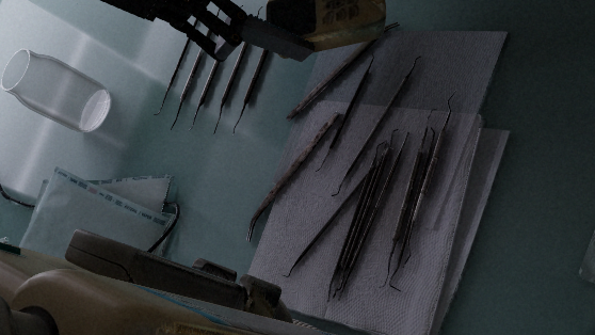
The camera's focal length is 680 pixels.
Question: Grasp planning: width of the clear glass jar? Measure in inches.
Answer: Somewhere near 3.1 inches.

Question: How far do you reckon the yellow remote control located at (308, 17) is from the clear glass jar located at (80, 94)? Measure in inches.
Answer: Close to 19.8 inches.

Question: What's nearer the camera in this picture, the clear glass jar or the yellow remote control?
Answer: Pretty sure it's the yellow remote control.

